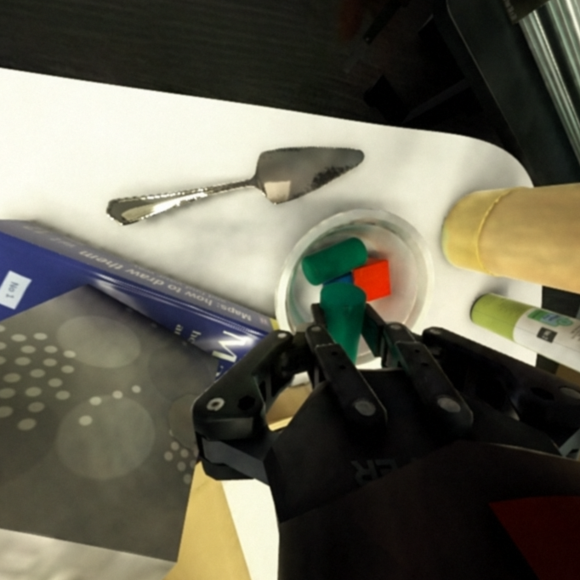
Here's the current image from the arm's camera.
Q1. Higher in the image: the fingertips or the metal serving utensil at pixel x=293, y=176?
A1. The metal serving utensil at pixel x=293, y=176 is higher in the image.

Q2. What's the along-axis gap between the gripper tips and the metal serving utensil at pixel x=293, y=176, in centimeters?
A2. Estimated 8.4 centimeters.

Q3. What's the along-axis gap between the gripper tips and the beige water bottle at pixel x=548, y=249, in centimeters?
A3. Estimated 2.3 centimeters.

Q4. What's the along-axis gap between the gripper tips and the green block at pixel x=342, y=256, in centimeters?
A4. Estimated 5.8 centimeters.

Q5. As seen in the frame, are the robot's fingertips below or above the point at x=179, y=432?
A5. In the frame, the robot's fingertips are above the point at x=179, y=432.

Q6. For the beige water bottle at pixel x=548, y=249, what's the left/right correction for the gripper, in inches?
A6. 6.7 inches right, roughly.

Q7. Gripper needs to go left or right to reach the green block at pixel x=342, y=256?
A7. Right!

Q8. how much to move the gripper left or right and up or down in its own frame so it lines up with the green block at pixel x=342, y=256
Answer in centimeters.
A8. It's 1.2 centimeters right and 3.3 centimeters up in the gripper's frame.

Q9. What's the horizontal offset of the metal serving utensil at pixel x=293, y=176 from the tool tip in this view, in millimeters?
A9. It comes to 33 millimeters left.

